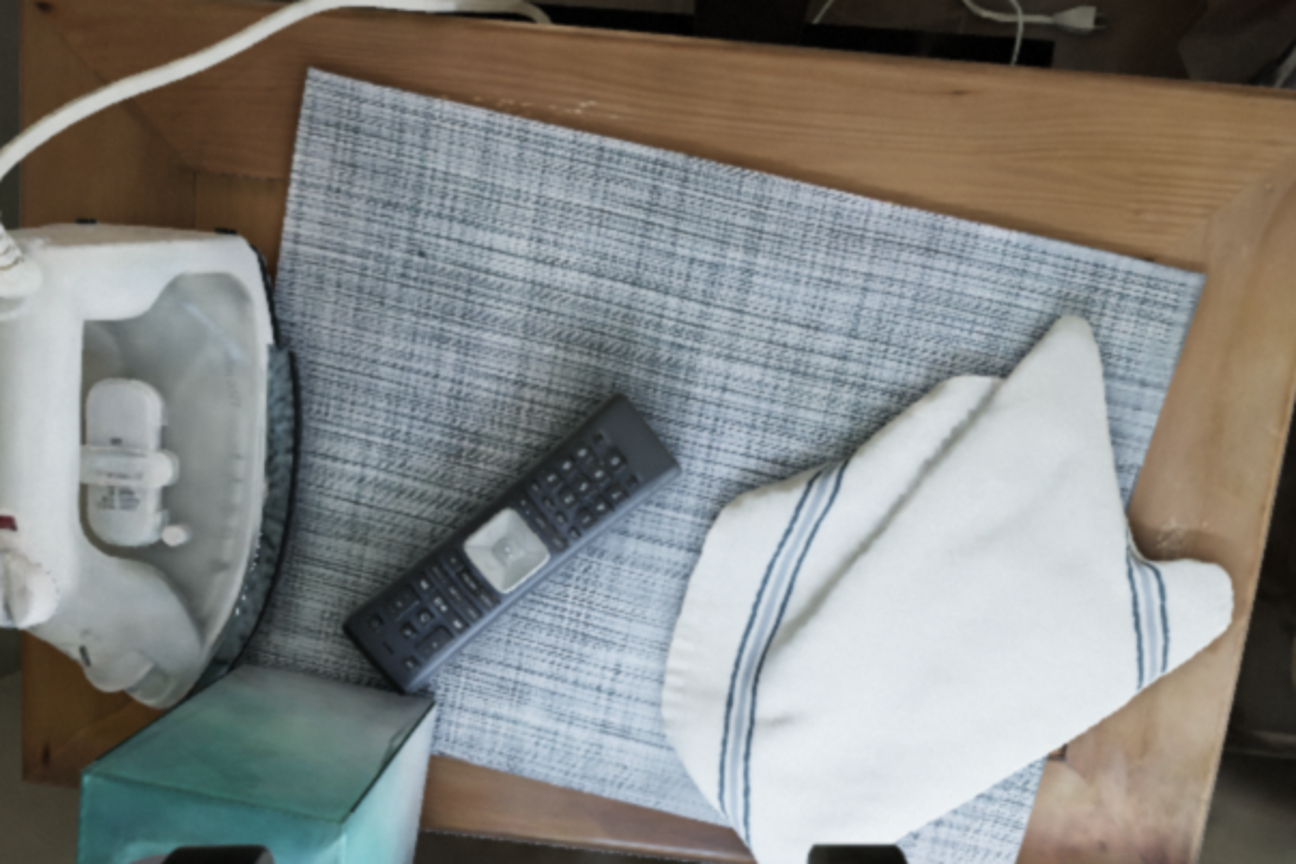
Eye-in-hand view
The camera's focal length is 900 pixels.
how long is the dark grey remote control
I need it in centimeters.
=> I make the dark grey remote control about 18.6 cm.
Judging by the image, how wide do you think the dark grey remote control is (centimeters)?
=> My estimate is 4.8 cm.
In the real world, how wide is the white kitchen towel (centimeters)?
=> 25.7 cm, roughly.
